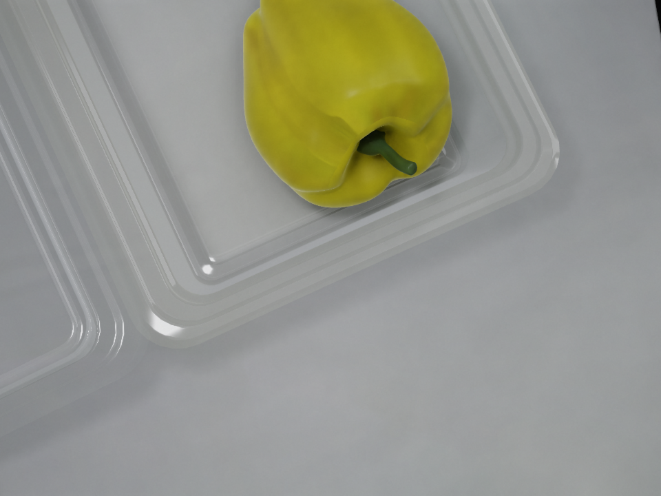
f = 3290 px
- how far is pixel (392, 291) from the yellow pepper at (303, 139) in real life
(in m) Roughly is fine.
= 0.1
- Along the viewing direction, how far away is pixel (468, 297)? (in m) Roughly is fine.
= 1.3
- Camera-to-yellow pepper at (303, 139) range? (in m) Roughly is fine.
= 1.2
- Compute the depth of pixel (597, 89) in camera coordinates. (in m) Roughly is fine.
= 1.3
